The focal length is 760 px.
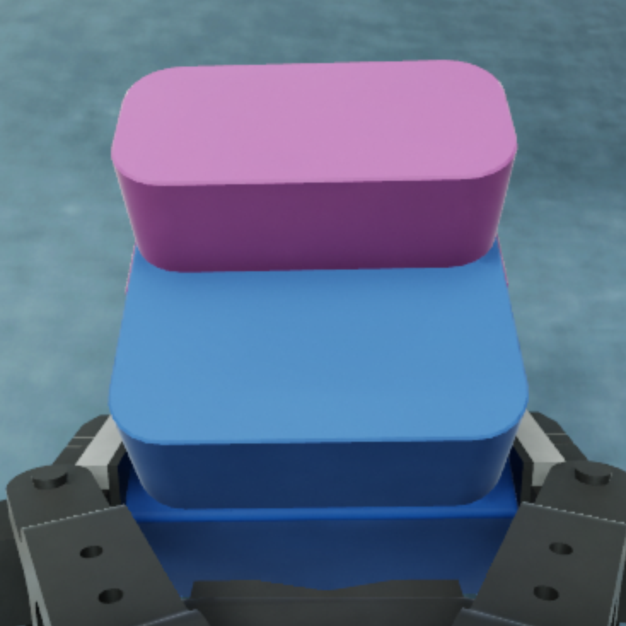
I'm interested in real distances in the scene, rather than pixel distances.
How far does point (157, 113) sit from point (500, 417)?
0.068m

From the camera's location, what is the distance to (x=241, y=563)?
133 millimetres

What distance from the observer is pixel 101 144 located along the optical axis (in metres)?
0.257

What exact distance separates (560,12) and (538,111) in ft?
0.206

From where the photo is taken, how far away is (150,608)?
72mm

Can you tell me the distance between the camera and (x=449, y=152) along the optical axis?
0.111 m

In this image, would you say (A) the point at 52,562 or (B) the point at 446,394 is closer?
(A) the point at 52,562

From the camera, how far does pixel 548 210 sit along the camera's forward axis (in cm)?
24.2

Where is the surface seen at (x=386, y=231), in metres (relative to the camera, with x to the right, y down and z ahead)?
(0.011, -0.012, 0.115)

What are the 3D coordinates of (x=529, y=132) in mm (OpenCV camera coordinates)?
(74, -62, 264)

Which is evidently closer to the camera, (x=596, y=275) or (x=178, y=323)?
(x=178, y=323)

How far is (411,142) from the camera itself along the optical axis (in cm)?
11.2

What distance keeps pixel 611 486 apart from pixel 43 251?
0.584 ft

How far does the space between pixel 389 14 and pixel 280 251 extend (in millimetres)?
217

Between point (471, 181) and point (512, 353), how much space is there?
25mm

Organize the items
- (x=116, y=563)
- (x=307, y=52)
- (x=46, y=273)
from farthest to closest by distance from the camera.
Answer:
(x=307, y=52) → (x=46, y=273) → (x=116, y=563)

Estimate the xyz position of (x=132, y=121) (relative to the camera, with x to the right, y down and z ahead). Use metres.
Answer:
(-0.028, -0.029, 0.117)

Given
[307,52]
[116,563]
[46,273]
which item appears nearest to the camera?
[116,563]

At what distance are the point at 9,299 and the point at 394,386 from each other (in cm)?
14.8

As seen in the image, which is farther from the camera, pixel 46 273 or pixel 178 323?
pixel 46 273

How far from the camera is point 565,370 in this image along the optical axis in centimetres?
20.6

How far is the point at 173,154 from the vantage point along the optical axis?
11.2 cm

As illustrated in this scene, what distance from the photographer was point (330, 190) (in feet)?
0.357
